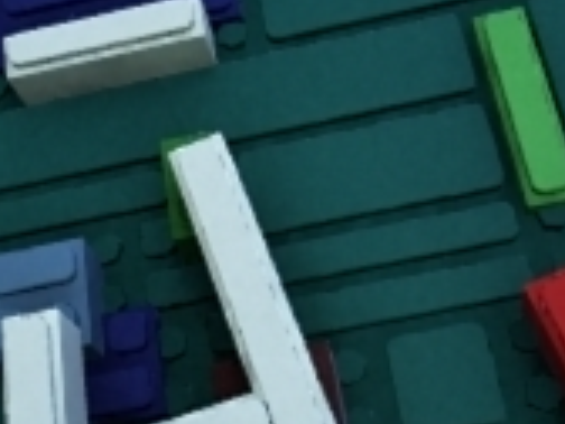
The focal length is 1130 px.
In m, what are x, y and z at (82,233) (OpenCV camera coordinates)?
(-0.030, 0.003, 0.170)

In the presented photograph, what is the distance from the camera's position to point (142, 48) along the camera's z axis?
17.0cm

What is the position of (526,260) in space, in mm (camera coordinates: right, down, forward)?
(33, 6, 158)

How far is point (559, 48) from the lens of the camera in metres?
0.169

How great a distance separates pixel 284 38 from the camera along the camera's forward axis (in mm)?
177

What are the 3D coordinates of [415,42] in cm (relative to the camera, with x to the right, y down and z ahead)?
(2.0, -2.6, 17.3)

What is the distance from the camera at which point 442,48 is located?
0.172 m

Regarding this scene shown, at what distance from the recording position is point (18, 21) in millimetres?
183

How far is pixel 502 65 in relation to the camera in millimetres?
165

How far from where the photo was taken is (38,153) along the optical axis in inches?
6.87

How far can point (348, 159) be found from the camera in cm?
16.7

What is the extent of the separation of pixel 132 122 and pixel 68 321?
0.038 m

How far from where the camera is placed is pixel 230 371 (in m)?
0.147
